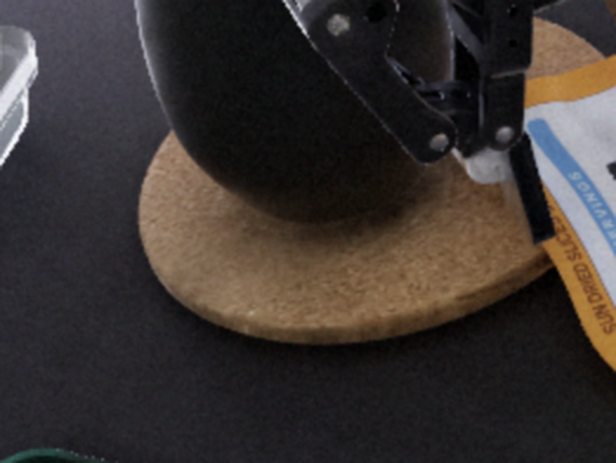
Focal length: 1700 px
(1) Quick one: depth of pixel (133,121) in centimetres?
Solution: 69.4 centimeters
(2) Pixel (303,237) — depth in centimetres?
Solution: 59.2 centimeters
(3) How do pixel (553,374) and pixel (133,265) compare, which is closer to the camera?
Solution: pixel (553,374)
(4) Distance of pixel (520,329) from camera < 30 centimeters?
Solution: no
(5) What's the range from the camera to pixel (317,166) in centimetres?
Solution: 55.5 centimeters
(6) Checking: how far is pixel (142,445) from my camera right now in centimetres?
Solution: 55.1 centimeters
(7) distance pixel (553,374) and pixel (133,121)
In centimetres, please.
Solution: 24.1 centimeters
